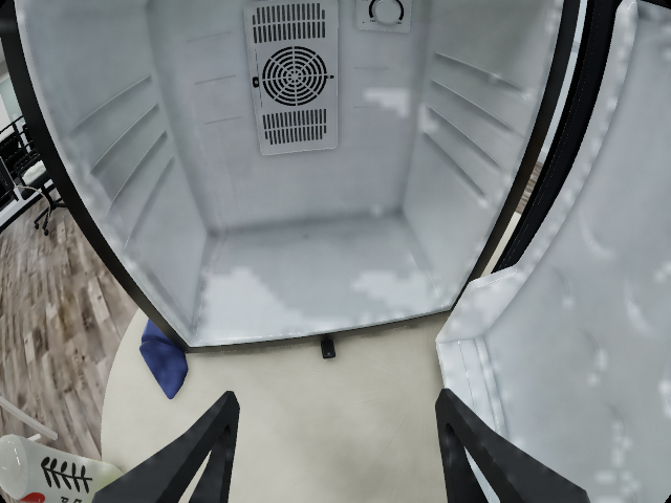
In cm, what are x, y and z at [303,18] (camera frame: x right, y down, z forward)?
(-3.8, -27.4, 25.6)

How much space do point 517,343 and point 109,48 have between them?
49.0 centimetres

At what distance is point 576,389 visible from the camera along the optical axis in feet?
0.478

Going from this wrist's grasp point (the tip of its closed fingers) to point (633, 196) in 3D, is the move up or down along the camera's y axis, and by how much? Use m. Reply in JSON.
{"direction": "up", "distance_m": 0.098}

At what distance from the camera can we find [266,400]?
1.092ft

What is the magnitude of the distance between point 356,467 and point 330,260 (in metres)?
0.298

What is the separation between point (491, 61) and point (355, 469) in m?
0.461

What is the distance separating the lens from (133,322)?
40.6 centimetres

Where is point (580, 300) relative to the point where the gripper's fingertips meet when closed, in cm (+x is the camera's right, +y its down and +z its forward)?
(18.1, -2.8, 4.5)

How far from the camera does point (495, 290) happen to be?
0.237m

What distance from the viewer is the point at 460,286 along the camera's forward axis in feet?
1.121

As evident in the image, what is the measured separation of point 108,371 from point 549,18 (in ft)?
5.560

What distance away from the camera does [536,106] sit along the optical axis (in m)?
0.169

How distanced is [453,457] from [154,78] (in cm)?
43.3

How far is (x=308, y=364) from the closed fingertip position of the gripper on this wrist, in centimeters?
27.8

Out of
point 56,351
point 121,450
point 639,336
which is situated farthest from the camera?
point 56,351

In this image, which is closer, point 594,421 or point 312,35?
point 594,421

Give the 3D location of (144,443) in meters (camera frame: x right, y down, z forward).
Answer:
(-0.267, 0.268, 0.270)

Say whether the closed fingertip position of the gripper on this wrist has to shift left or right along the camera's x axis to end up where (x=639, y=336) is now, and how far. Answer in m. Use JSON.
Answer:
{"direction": "right", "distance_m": 0.182}

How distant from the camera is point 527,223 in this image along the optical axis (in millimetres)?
218

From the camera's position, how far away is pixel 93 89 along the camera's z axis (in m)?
0.148

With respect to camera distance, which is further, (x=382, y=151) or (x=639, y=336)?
(x=382, y=151)

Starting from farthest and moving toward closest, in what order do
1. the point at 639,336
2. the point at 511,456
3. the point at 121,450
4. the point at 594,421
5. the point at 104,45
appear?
1. the point at 121,450
2. the point at 104,45
3. the point at 594,421
4. the point at 639,336
5. the point at 511,456

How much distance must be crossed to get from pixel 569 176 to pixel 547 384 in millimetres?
175

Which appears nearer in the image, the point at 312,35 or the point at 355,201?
the point at 312,35

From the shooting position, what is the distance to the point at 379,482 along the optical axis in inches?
10.14

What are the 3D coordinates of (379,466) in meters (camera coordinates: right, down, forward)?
(0.052, 0.258, 0.272)
